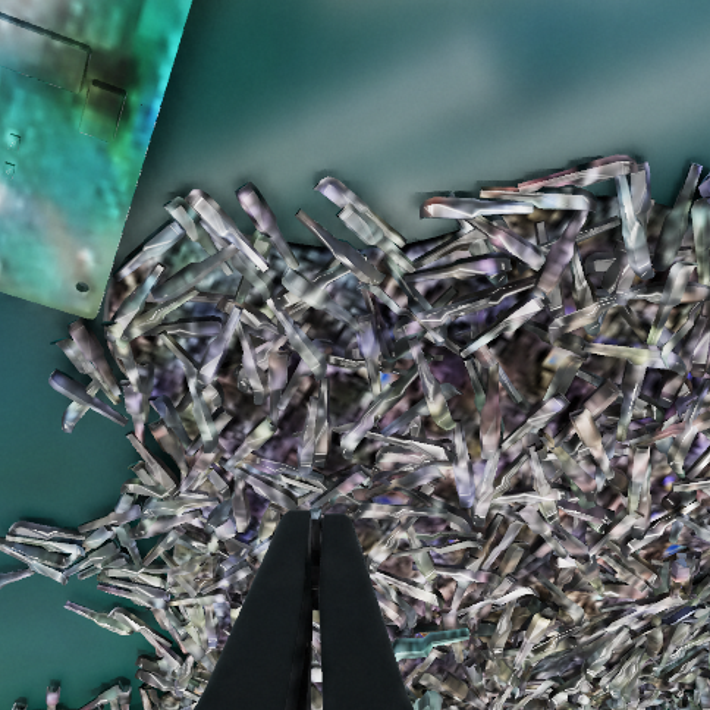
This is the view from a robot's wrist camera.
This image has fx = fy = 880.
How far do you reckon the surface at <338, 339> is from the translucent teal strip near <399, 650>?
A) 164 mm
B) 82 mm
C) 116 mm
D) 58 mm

D

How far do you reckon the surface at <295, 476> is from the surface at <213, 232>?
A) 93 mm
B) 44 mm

B

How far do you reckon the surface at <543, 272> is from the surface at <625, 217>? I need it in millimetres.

12 mm.

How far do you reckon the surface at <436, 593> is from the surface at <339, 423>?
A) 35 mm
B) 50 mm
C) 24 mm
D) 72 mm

A

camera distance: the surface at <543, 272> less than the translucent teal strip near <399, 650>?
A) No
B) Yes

B

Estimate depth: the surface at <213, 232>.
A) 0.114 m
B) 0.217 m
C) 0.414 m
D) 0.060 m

A

